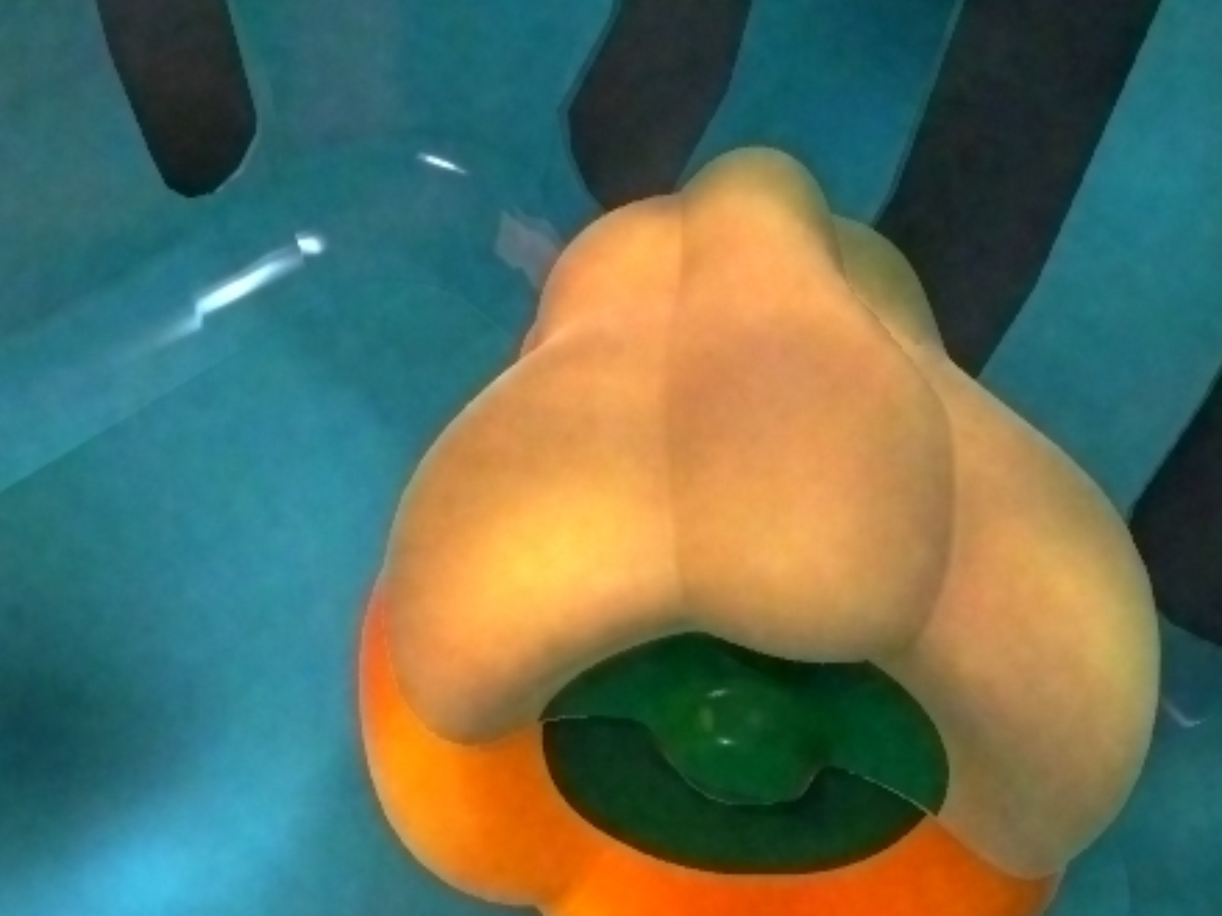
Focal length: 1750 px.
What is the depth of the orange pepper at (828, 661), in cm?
10.1
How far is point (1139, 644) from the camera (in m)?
0.099
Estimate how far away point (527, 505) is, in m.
0.099
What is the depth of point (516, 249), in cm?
17.3
